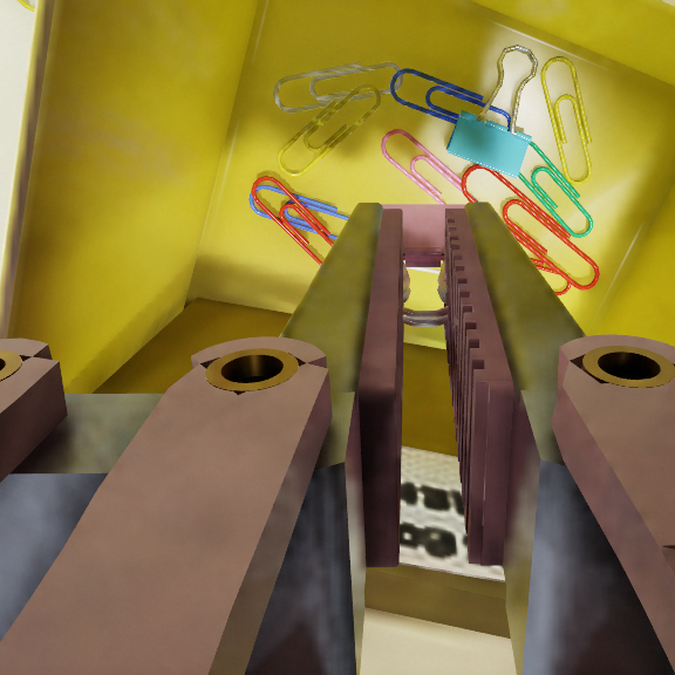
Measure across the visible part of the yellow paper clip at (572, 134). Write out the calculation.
Real size ≈ 3.3 cm
Edge pixels: (553, 57), (585, 182)
Size in pixels = √((585 - 553)² + (182 - 57)²) = 129 px
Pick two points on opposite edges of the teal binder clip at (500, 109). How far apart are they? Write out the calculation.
Real size ≈ 3.1 cm
Edge pixels: (480, 165), (524, 47)
Size in pixels = √((524 - 480)² + (165 - 47)²) = 126 px
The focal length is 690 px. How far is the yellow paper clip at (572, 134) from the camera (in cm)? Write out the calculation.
Depth = focal length · real size / size in pixels = 690 · 3.3 / 129 = 17.7 cm
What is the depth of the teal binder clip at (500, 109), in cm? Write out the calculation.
Depth = focal length · real size / size in pixels = 690 · 3.1 / 126 = 17.0 cm
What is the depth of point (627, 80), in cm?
17.9
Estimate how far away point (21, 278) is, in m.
0.101
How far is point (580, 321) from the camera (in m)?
0.207
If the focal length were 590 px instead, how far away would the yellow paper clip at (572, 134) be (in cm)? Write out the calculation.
Depth = focal length · real size / size in pixels = 590 · 3.3 / 129 = 15.1 cm
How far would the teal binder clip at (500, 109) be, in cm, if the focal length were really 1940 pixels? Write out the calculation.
Depth = focal length · real size / size in pixels = 1940 · 3.1 / 126 = 47.7 cm
